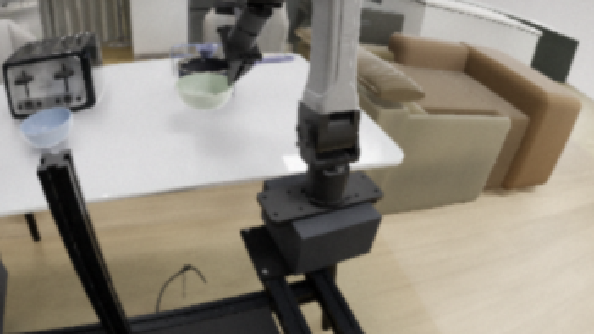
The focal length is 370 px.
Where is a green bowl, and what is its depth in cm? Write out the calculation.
Pixel: (198, 87)
Edge pixels: (176, 91), (233, 91)
Apparent span = 233 − 176 = 57 px
True span ≈ 12.1 cm
Distance = focal length × true span / apparent span = 370 × 12.1 / 57 = 78.5 cm
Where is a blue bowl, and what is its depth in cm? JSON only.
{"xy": [44, 121], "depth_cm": 79.6}
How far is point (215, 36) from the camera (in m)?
1.85
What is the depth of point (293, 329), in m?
0.49
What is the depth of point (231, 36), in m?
0.71
